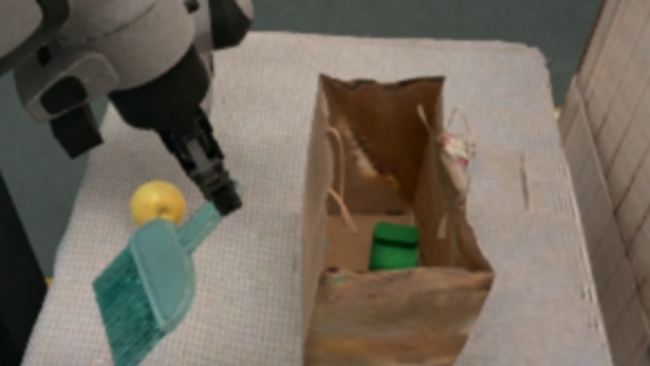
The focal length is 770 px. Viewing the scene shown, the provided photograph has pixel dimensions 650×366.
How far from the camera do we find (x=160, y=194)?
1.044 m

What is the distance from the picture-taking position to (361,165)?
1.049 m

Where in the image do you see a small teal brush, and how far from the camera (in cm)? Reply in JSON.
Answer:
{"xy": [160, 279], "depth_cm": 69.3}

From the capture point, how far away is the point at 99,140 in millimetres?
542

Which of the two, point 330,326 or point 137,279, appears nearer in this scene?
point 137,279

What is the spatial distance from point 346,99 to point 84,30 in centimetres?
50.5

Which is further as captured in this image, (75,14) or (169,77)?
(169,77)

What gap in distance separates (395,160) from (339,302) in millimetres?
312

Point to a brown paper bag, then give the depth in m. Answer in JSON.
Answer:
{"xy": [350, 328], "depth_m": 0.817}

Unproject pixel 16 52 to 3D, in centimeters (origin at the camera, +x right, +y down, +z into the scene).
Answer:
(-18.3, -7.7, 45.9)

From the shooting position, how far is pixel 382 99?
96.4 centimetres

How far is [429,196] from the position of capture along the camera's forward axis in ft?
3.302

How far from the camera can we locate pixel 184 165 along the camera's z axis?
616mm

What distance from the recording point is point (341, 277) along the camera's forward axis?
0.763 m

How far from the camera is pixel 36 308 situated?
139.7 cm

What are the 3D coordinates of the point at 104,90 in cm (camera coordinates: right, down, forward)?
(-15.1, -6.3, 52.9)

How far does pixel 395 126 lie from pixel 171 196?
1.041 ft

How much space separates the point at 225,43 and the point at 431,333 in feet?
1.322
